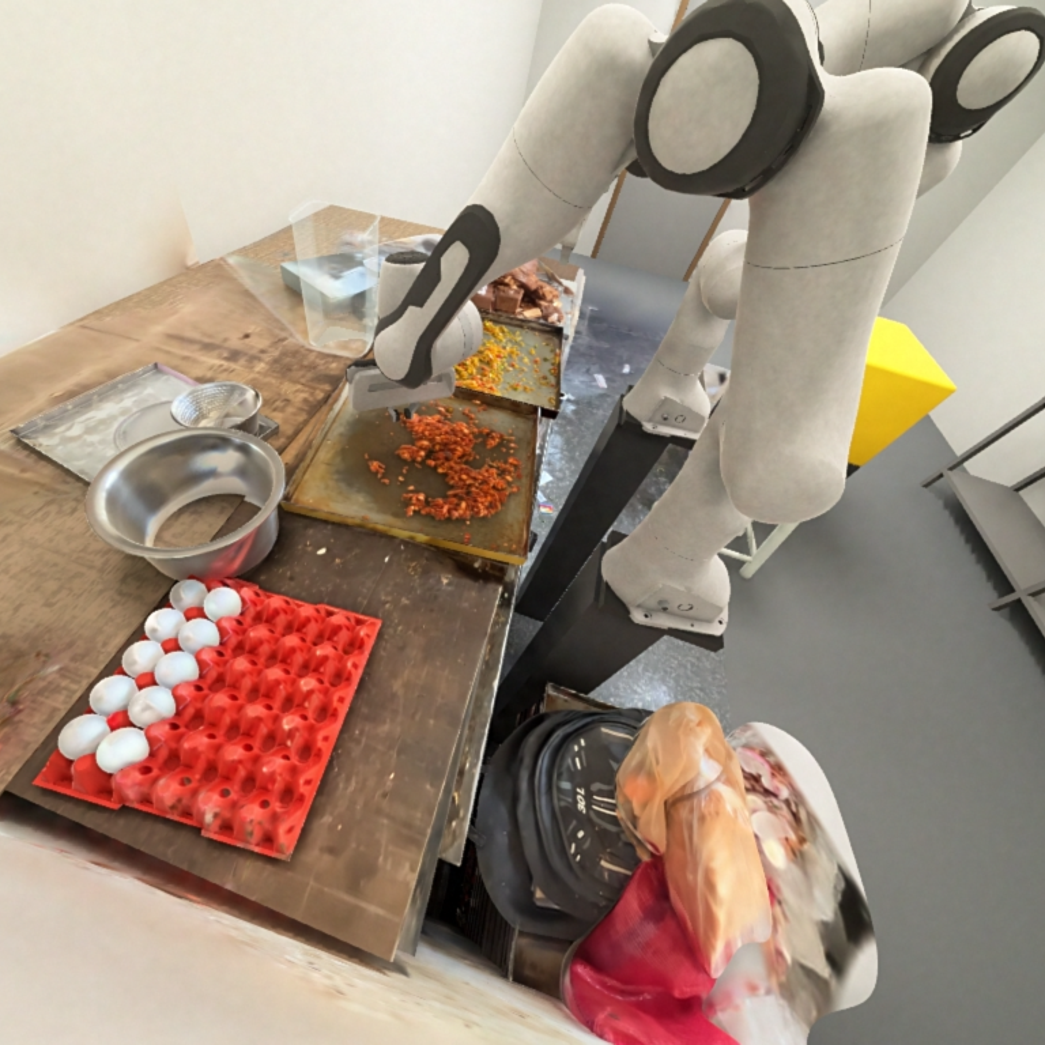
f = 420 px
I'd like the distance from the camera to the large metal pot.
The estimated depth of the large metal pot from the camera is 62.5 cm.
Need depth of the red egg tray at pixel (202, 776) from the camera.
The camera is separated from the red egg tray at pixel (202, 776) by 49.1 cm.
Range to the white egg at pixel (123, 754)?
From where the picture was taken, the white egg at pixel (123, 754) is about 44.9 cm away.
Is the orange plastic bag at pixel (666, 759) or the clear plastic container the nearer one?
Between the orange plastic bag at pixel (666, 759) and the clear plastic container, the one more in the foreground is the orange plastic bag.
